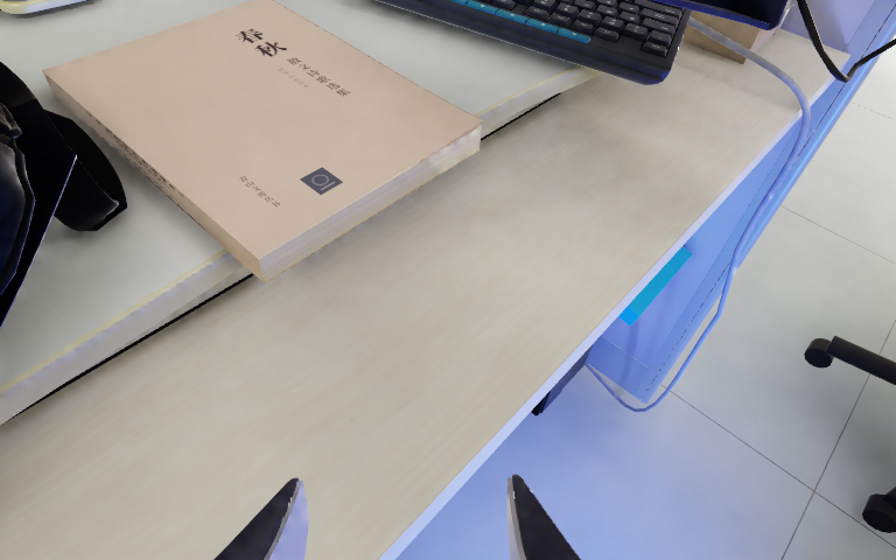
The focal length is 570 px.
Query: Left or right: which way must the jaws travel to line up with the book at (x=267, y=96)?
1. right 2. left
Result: 2
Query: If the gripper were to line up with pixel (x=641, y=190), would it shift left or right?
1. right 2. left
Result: 1
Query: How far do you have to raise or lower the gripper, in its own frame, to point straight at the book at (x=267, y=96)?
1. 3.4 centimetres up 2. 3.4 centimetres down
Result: 1
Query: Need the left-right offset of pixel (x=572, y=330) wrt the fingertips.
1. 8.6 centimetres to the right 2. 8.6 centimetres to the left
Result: 1
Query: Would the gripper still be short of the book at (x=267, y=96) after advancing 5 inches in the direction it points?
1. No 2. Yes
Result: 2
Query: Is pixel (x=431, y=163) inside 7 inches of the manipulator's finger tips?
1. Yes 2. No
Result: 2
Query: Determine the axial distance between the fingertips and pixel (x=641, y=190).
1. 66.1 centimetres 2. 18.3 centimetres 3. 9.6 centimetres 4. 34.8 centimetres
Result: 4
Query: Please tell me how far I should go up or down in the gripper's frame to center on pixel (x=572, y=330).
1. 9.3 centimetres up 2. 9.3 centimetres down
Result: 2
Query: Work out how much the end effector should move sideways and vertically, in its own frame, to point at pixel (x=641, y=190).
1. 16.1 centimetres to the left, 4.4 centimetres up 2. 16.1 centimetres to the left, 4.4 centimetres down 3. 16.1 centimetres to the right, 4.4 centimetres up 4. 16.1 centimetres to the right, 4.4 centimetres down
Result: 4
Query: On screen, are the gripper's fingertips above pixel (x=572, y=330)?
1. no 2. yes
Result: 1
